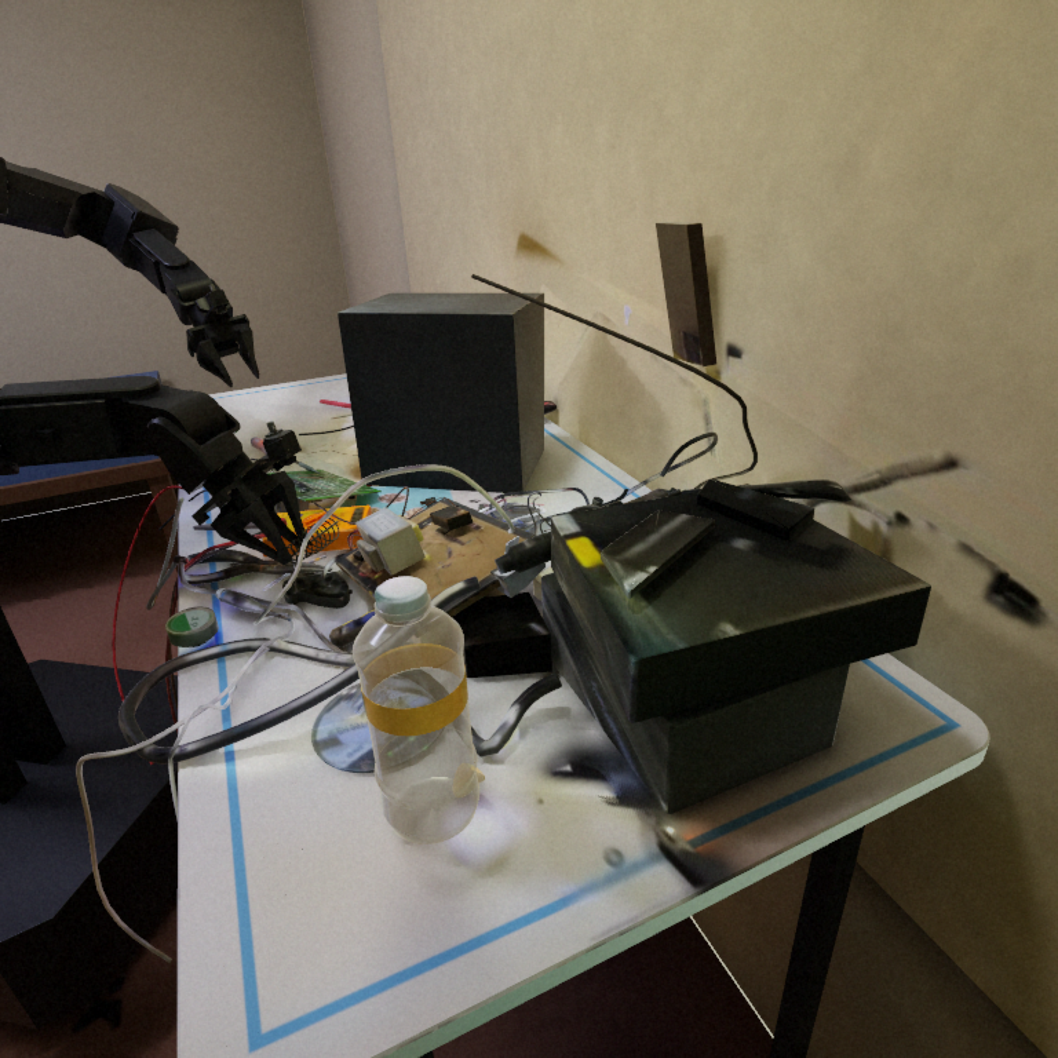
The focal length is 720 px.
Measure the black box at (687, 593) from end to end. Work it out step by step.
Actual size ≈ 24.6 cm
Opposite edges: (580, 623), (861, 545)
Apparent size = √((861 - 580)² + (623 - 545)²) = 292 px
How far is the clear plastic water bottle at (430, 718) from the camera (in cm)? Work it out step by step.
Actual size ≈ 7.0 cm
Opposite edges: (369, 728), (469, 713)
Apparent size = √((469 - 369)² + (728 - 713)²) = 101 px
Distance from the camera = focal length × actual size / apparent size = 720 × 7.0 / 101 = 49.9 cm
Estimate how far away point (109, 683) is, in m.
1.573
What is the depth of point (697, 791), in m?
0.547
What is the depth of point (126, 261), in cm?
130.6
